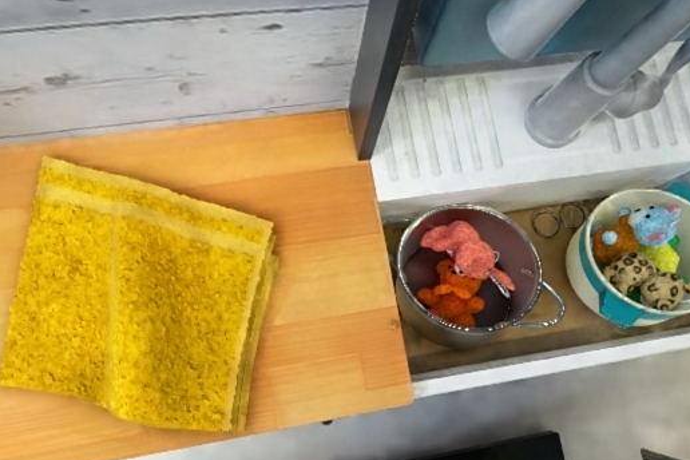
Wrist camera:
need width of the yellow towel at (149, 264)
In cm, please. Tell me briefly.
17.7 cm

